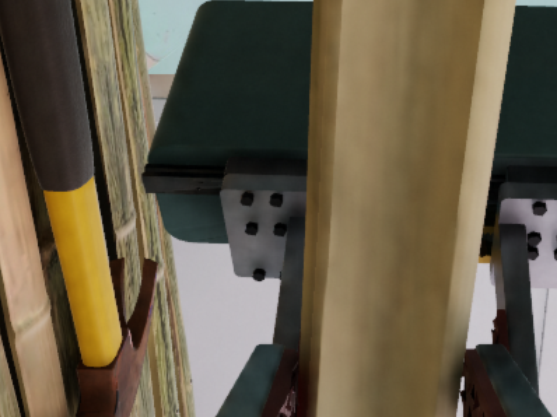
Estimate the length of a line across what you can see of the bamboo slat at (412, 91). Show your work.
True size: about 2.8 cm
Edge pixels: (310, 86), (502, 96)
Size in pixels = sqrt((502 - 310)^2 + (96 - 86)^2) = 192 px
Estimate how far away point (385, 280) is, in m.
0.138
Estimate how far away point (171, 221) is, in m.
0.255
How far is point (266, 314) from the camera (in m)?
1.459
